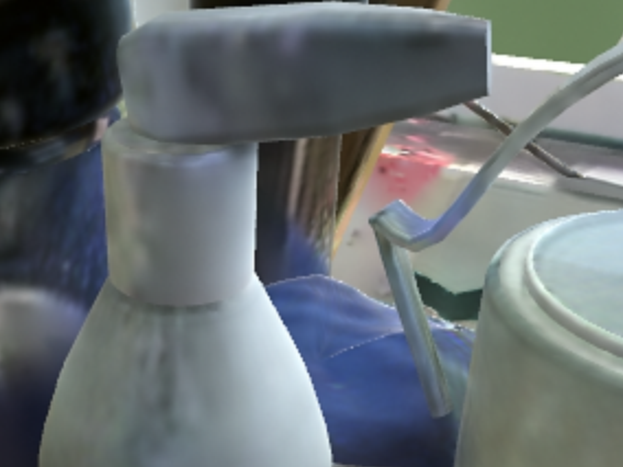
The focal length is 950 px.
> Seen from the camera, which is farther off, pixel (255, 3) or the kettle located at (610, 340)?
Pixel (255, 3), it's more distant.
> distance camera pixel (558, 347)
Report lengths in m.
Maybe 0.28 meters.
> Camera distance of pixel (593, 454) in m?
Somewhere near 0.28 meters.
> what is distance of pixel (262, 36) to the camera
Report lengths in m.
Depth: 0.16 meters.
